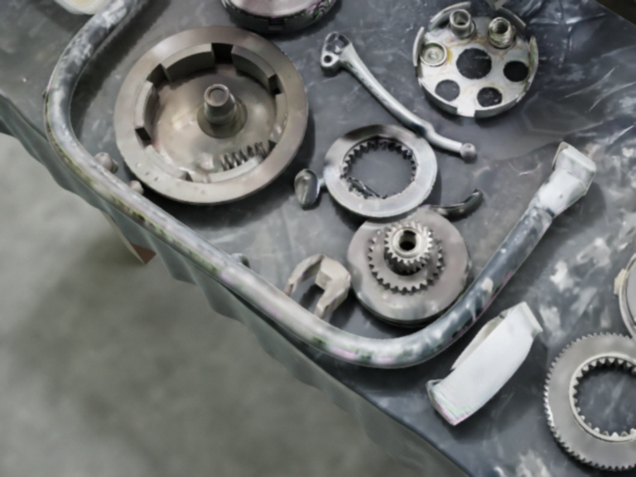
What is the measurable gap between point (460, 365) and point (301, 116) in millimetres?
249

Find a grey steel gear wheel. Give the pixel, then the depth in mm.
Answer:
(561, 422), 783 mm

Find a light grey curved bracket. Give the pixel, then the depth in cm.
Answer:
(457, 400), 77.8 cm

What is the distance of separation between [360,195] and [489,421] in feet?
0.69

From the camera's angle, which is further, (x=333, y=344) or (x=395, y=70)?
(x=395, y=70)

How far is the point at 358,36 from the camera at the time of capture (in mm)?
924

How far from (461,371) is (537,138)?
0.23m

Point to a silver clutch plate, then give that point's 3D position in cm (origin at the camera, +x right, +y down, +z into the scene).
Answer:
[465, 102], at (12.9, -11.8, 89.2)

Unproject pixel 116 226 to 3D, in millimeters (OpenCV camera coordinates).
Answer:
(-297, -18, 1511)

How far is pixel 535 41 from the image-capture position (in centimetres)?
88.5

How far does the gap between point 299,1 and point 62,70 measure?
0.702 ft

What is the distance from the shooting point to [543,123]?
88.3 cm

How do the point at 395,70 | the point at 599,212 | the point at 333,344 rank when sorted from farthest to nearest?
the point at 395,70 > the point at 599,212 > the point at 333,344

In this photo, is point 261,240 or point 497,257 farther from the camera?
point 261,240

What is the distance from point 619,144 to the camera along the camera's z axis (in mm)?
872

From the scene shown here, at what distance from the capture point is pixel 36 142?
970mm

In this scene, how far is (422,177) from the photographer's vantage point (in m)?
0.85

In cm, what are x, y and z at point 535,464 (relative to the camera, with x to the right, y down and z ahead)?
(16.7, 17.4, 78.9)

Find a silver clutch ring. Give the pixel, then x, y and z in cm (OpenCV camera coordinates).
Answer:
(344, 189), at (2.2, -4.1, 84.9)

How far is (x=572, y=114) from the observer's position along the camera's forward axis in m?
0.88

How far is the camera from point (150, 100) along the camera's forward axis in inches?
35.10
